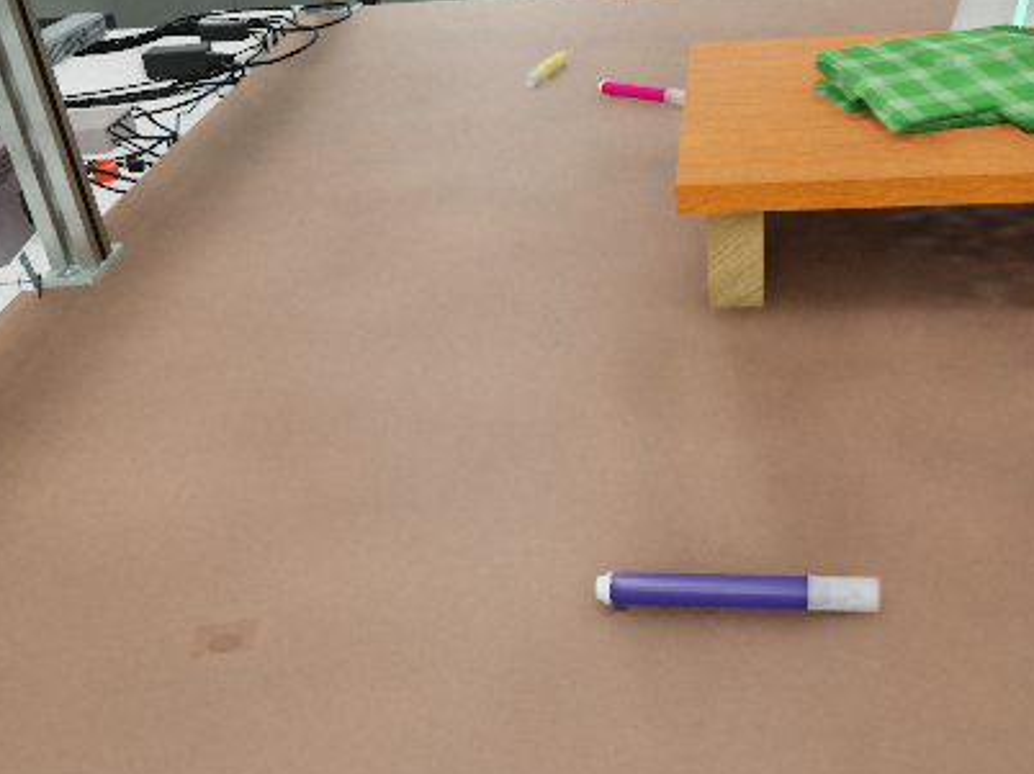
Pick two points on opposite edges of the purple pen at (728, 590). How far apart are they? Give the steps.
Actual size ~ 10.0 cm
Edge pixels: (597, 588), (807, 592)
Size in the image = sqrt((807 - 597)**2 + (592 - 588)**2) = 210 px
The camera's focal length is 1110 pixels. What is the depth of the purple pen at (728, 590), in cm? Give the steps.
Distance = focal length * actual size / size in the image = 1110 * 10.0 / 210 = 52.9 cm
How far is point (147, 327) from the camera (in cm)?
84.7
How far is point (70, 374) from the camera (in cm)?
78.6
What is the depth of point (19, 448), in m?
0.701
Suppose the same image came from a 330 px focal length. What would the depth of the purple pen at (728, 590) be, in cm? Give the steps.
Distance = focal length * actual size / size in the image = 330 * 10.0 / 210 = 15.7 cm
